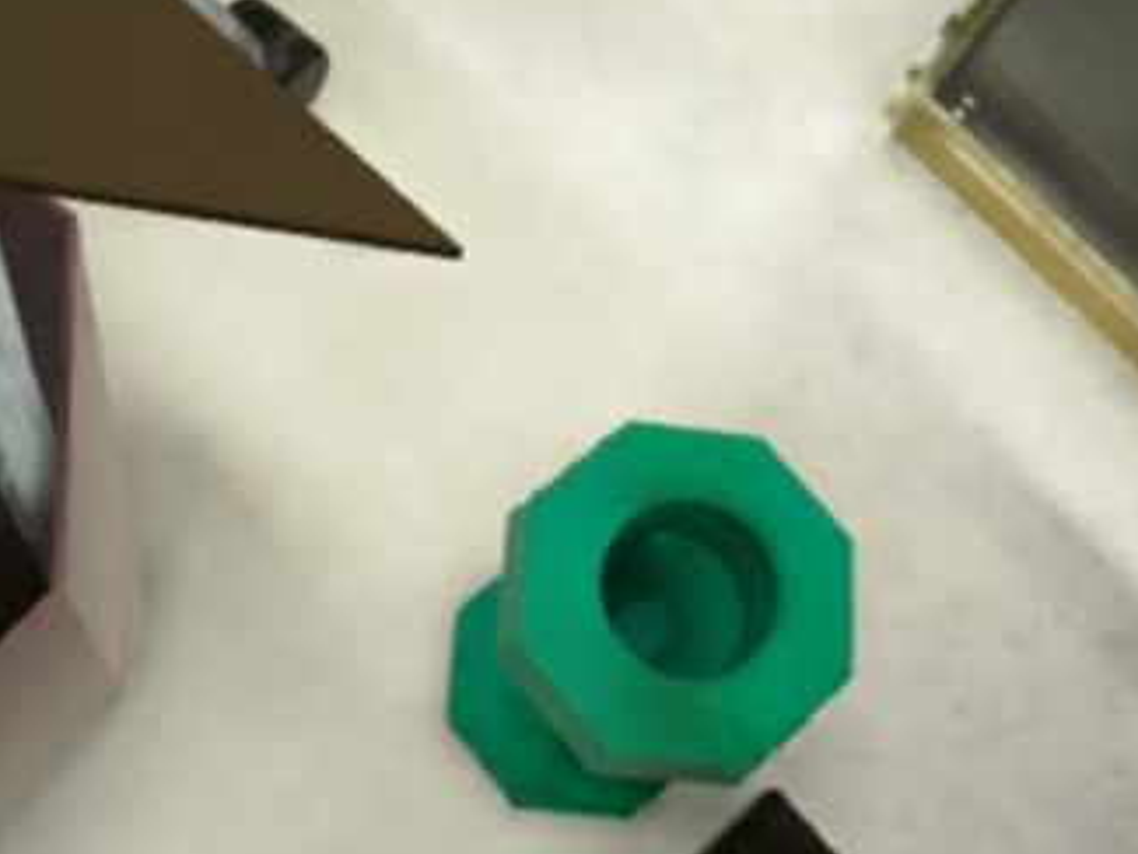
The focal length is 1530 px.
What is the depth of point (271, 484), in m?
0.755
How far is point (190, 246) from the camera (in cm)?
79.0
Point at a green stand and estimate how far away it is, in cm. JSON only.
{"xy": [635, 589], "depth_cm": 61.6}
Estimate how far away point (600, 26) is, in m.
0.868
